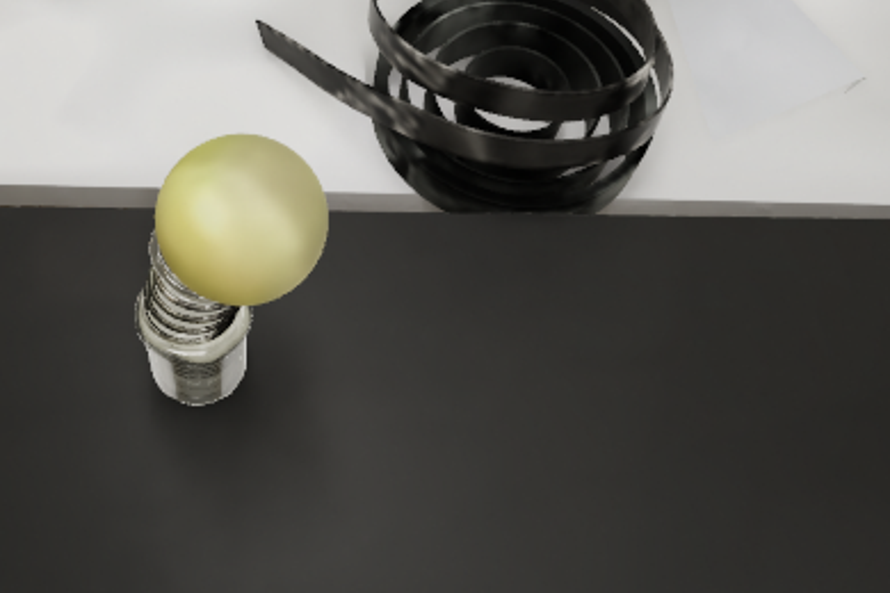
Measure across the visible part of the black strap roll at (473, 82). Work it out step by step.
True size ≈ 25.4 cm
Endpoints: (310, 82), (672, 82)
Apparent size = 672 - 310 = 362 px
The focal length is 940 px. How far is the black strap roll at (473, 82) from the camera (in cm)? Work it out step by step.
Distance from the camera = focal length * true size / apparent size = 940 * 25.4 / 362 = 66.0 cm
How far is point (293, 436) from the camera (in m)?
0.506
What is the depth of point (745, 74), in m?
0.718
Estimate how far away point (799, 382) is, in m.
0.567
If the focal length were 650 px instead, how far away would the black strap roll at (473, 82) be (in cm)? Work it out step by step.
Distance from the camera = focal length * true size / apparent size = 650 * 25.4 / 362 = 45.6 cm
